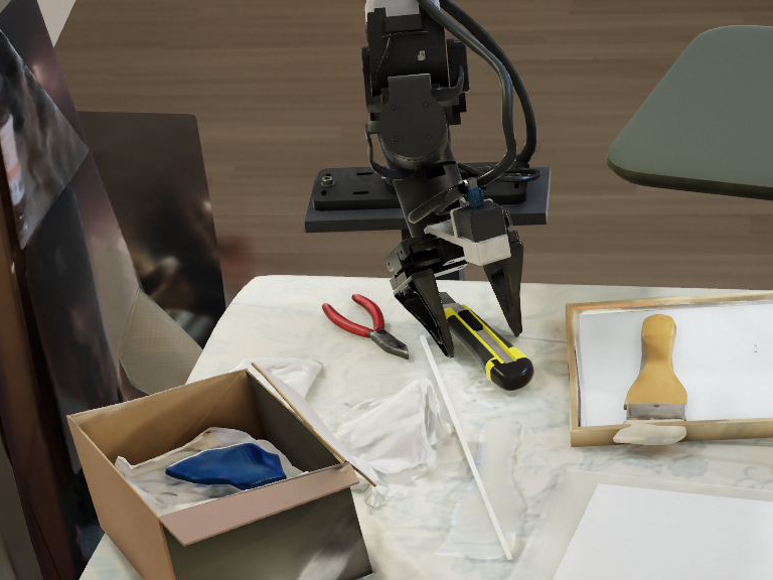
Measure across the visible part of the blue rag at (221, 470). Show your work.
True span ≈ 8.0 cm
Endpoints: (177, 479), (279, 459)
Apparent span = √((279 - 177)² + (479 - 459)²) = 104 px
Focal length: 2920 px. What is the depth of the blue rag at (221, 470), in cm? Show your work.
Distance from the camera = focal length × true span / apparent span = 2920 × 8.0 / 104 = 224.6 cm
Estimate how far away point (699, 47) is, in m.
3.304
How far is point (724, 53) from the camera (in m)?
3.278
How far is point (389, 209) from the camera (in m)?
2.711
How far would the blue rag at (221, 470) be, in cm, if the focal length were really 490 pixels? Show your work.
Distance from the camera = focal length × true span / apparent span = 490 × 8.0 / 104 = 37.7 cm
